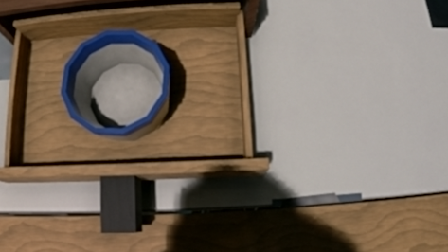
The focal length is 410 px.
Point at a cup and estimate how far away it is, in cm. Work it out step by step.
Pixel: (118, 93)
Edges: (115, 30), (115, 139)
Apparent size = 139 - 30 = 109 px
Actual size: about 4.9 cm
Depth = focal length * actual size / apparent size = 410 * 4.9 / 109 = 18.4 cm
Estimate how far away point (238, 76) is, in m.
0.202
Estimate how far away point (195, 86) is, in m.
0.201
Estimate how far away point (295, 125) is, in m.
0.208
